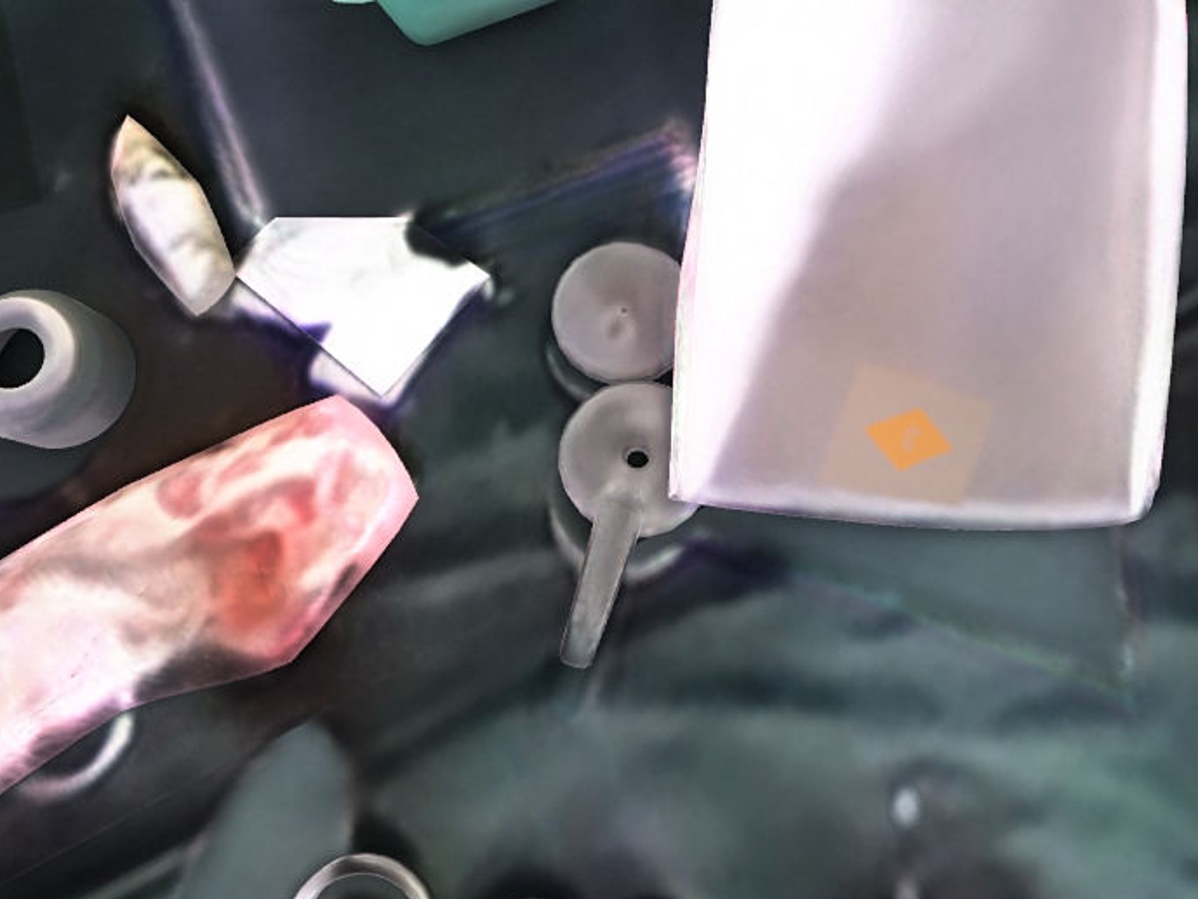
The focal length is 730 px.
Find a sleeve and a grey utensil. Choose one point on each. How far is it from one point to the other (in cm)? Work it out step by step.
Sleeve: at (61, 416), depth ≈ 31.8 cm
Grey utensil: at (585, 440), depth ≈ 32.3 cm
Gap across the image ≈ 22.7 cm
Depth gap = 32.3 − 31.8 = 0.5 cm
Straight-line distance = √(gap across the image² + depth gap²) = √(22.7² + 0.5²) = 22.7 cm
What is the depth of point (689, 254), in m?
0.302
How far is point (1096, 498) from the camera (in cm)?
33.2
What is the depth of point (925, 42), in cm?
32.4
